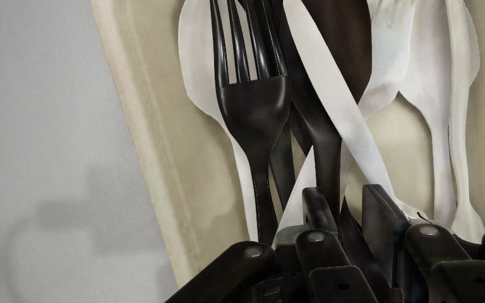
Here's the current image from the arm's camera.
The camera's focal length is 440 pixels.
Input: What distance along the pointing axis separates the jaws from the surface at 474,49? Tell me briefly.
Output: 21 mm more.
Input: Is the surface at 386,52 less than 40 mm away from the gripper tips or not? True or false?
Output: False
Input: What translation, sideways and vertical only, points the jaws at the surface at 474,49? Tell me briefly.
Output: Roughly 52 mm right and 59 mm up.
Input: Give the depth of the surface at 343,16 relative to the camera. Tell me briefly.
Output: Close to 156 mm.
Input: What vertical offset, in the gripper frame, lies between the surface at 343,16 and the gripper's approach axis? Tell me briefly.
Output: Go 72 mm up.
